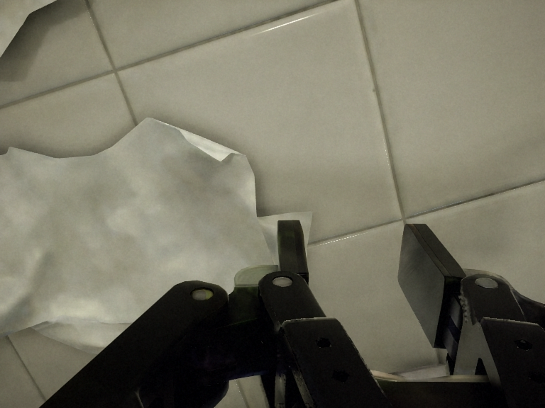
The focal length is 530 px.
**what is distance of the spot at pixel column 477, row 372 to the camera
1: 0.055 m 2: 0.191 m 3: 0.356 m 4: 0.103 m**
4

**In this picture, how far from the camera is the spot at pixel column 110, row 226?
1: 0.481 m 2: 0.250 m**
2

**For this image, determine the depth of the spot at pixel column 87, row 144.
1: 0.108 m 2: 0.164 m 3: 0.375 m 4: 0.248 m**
4

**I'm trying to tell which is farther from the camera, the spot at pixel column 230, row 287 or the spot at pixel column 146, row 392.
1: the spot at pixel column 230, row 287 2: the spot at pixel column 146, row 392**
1

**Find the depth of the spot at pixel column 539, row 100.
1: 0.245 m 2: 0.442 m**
1

